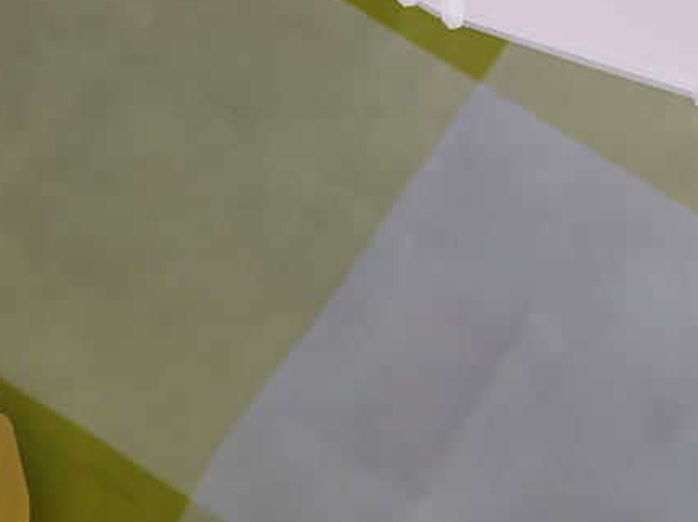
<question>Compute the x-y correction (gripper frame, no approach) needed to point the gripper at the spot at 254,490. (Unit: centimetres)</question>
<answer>left 2.4 centimetres / down 1.8 centimetres</answer>
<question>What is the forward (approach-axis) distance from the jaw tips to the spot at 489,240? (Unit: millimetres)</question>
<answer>39 millimetres</answer>
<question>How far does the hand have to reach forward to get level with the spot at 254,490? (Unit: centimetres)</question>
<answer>1.5 centimetres</answer>
